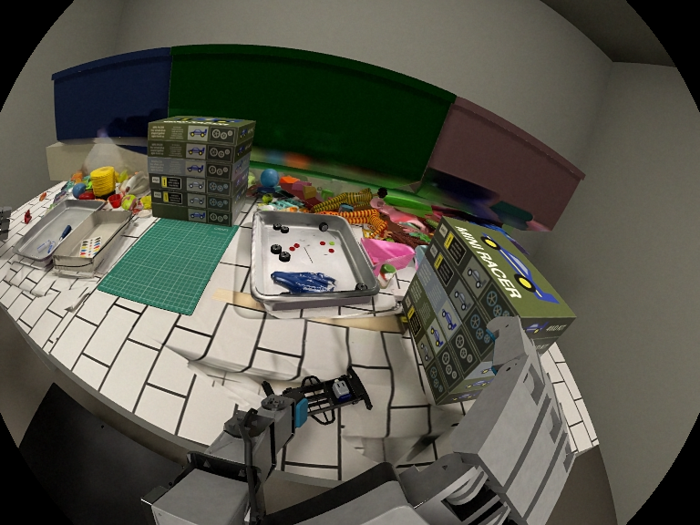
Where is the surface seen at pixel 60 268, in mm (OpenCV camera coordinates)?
(-662, 14, 334)

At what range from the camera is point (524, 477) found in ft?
0.231

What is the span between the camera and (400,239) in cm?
67.0

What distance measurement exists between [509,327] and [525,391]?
0.065 m

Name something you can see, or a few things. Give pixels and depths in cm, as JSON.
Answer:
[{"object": "model kit box", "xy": [173, 195], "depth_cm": 51.5}, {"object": "black chassis", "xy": [334, 392], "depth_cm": 32.4}, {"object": "grey box", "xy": [70, 247], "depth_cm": 38.4}, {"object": "green cutting mat", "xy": [155, 274], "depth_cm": 39.8}, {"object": "grey parts tray", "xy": [346, 271], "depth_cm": 56.4}]

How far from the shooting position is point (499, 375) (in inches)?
4.34

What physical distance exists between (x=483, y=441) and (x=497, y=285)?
0.239 m

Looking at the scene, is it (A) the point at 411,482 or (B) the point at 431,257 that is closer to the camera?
(A) the point at 411,482

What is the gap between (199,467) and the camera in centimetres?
8.6

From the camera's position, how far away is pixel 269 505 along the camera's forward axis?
60.1cm

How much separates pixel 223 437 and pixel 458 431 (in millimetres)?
117

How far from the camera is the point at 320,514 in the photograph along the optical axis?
0.071m

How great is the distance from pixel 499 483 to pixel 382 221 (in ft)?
2.184

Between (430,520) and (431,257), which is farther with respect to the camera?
(431,257)

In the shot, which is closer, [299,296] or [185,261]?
[299,296]

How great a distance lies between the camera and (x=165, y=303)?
0.358 metres

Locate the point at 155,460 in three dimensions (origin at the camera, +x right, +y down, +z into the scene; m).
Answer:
(-0.467, 0.475, 0.374)

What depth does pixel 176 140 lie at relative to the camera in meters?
0.440
